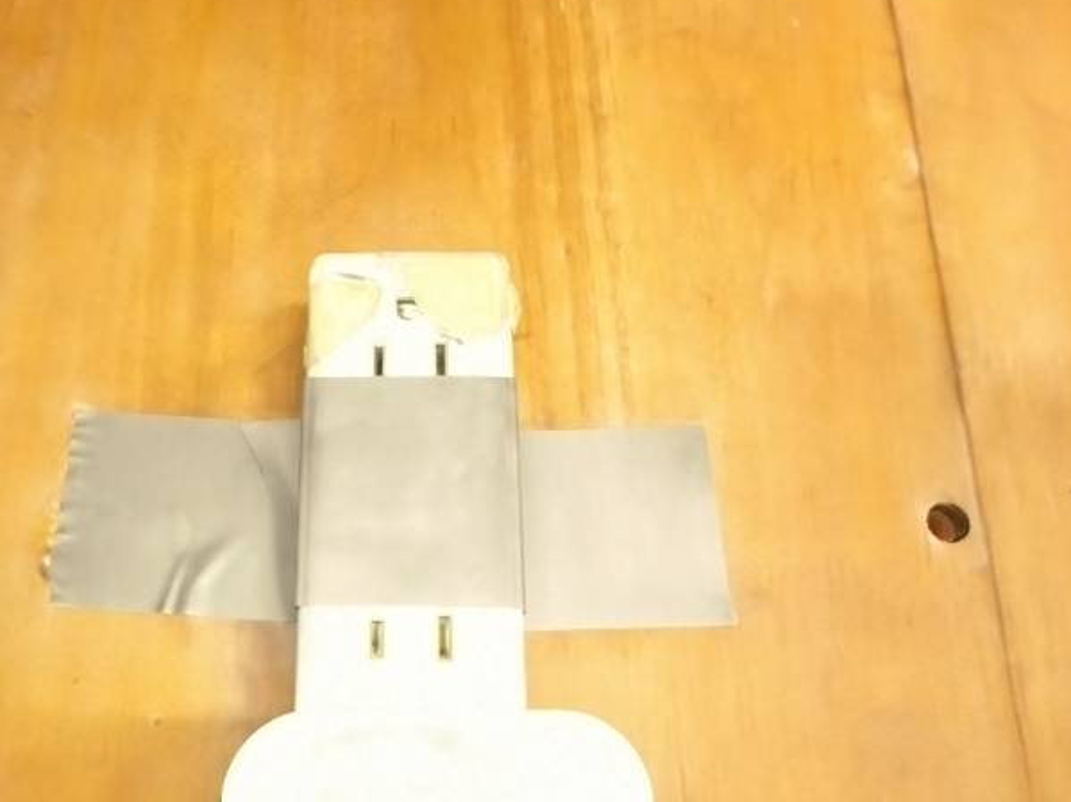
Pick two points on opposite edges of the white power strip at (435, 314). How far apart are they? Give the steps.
Real size ≈ 4.4 cm
Edge pixels: (307, 314), (519, 314)
Apparent size = 519 - 307 = 212 px
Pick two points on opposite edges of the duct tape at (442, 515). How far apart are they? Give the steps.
Real size ≈ 14.9 cm
Edge pixels: (62, 486), (716, 510)
Apparent size = √((716 - 62)² + (510 - 486)²) = 654 px
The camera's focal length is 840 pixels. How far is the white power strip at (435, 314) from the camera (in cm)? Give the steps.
Distance from the camera = focal length × real size / apparent size = 840 × 4.4 / 212 = 17.4 cm
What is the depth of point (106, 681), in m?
0.181
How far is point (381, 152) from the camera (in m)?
0.219
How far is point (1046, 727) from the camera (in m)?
0.178
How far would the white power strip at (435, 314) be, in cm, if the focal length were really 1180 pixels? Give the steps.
Distance from the camera = focal length × real size / apparent size = 1180 × 4.4 / 212 = 24.5 cm
